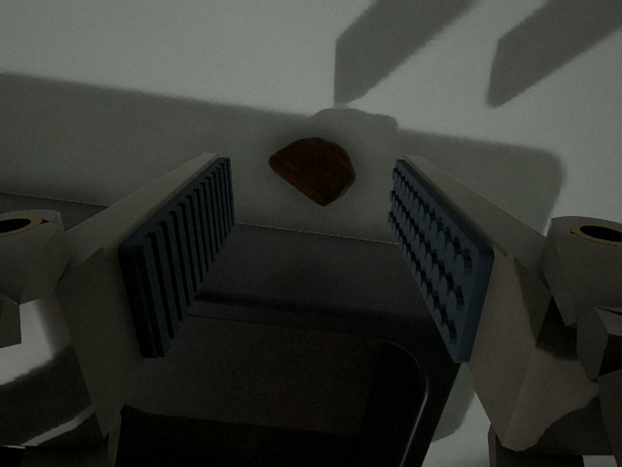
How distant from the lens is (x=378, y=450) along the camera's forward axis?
0.150m

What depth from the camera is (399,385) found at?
13.4 centimetres

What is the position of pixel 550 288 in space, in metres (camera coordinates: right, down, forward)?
(0.023, 0.005, 0.035)

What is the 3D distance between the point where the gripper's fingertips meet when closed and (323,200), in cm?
1.5

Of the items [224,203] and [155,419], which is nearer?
[224,203]

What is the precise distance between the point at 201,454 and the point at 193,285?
0.555 feet

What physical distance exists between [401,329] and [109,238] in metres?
0.080

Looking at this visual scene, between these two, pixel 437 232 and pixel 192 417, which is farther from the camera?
pixel 192 417

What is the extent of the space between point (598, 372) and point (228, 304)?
87mm

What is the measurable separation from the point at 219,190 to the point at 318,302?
4.2 centimetres

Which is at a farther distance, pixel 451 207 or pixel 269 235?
pixel 269 235

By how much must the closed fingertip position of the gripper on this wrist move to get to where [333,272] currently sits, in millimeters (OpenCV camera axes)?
(7, 25, 18)

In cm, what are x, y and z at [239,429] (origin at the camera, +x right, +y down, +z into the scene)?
(-3.7, 10.0, 18.6)

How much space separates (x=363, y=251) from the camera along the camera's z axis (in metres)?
0.138

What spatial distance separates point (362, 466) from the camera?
171 mm

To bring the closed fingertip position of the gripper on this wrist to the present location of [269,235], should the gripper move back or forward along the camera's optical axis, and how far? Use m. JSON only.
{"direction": "forward", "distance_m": 0.038}

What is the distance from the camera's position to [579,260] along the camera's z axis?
33 millimetres

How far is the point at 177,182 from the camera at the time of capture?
71mm

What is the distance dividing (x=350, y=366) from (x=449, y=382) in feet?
0.216

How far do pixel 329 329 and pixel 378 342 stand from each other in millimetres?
69

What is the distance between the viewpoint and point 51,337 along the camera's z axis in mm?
37

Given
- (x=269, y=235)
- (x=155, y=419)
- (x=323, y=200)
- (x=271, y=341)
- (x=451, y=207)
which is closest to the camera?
(x=451, y=207)

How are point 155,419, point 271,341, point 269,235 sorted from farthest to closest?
point 155,419 > point 271,341 > point 269,235

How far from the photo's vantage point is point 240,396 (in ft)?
0.582

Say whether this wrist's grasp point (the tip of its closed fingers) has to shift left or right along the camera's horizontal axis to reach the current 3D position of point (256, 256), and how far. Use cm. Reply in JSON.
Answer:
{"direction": "left", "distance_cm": 1.8}

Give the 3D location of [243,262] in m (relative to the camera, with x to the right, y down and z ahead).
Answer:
(-0.022, 0.009, 0.118)

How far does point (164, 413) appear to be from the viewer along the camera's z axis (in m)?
0.183
